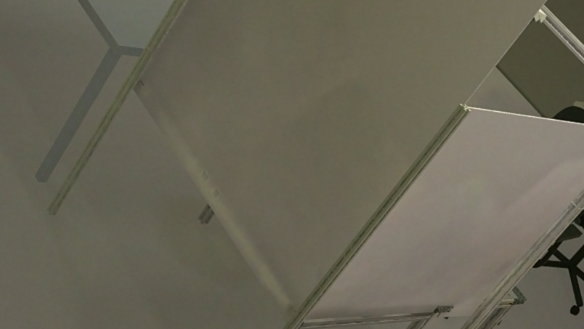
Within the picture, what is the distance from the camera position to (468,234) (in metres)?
4.219

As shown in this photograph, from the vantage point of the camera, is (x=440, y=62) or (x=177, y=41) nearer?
(x=440, y=62)

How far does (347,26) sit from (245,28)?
48.2cm

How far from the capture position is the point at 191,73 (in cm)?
443.2

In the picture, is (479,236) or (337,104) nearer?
(337,104)

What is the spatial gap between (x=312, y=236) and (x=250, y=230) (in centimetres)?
29.3

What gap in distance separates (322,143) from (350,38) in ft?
1.167

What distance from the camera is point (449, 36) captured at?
362.4cm

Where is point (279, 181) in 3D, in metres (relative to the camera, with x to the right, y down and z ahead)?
(-0.043, 0.059, 4.092)

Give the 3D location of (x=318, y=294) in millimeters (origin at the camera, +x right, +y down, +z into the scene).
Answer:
(86, 421, 3902)

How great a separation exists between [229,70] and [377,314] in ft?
3.334

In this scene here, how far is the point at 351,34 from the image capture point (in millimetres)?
3897

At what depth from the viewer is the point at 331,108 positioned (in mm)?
3941

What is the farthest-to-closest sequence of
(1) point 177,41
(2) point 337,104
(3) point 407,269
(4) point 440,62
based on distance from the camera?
(1) point 177,41 > (3) point 407,269 > (2) point 337,104 > (4) point 440,62

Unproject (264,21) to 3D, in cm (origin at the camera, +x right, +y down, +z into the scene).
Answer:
(-9.7, -49.7, 418.0)

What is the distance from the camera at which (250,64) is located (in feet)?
13.837

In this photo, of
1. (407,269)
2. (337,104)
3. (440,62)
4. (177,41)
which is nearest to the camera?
(440,62)

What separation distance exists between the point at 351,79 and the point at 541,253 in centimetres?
121.5

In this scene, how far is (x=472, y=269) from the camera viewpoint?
4.455m

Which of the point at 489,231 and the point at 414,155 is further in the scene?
the point at 489,231

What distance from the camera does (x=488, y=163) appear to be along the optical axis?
12.848 feet

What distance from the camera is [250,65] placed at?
4.217 meters

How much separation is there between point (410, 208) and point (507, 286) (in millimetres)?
983
